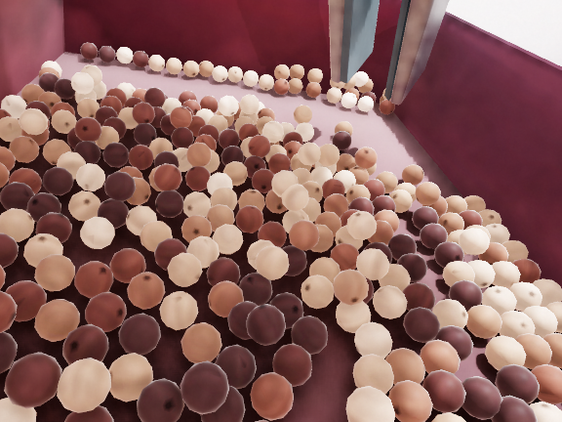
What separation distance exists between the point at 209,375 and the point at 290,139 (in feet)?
0.357

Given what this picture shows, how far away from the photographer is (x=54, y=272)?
0.271ft

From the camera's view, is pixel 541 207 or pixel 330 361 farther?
pixel 541 207

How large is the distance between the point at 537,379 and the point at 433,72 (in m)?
0.146

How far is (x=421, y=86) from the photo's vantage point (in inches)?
8.11

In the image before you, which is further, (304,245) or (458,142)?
(458,142)

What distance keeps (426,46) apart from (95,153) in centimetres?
11.5

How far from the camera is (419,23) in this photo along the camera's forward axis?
0.421 feet

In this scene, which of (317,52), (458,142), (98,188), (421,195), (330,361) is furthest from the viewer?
(317,52)

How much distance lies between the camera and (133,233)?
0.352ft

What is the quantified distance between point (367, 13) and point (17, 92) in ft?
0.440

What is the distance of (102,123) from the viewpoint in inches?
5.63

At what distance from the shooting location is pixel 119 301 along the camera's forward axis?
0.081 m

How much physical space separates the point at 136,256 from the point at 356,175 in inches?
3.32

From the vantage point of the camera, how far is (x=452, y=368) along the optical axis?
8.9cm

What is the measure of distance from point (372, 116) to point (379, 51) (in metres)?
0.035

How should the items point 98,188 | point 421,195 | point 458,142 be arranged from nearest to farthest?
point 98,188, point 421,195, point 458,142

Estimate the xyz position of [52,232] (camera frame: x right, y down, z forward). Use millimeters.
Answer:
(-53, 5, 93)

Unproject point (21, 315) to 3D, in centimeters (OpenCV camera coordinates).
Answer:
(-4.9, 2.0, 7.6)

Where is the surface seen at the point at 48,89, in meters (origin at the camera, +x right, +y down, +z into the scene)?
(-0.090, -0.047, 0.155)

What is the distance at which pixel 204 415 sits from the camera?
6.9 cm

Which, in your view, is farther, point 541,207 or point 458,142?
point 458,142

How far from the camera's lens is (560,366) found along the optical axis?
0.332 ft
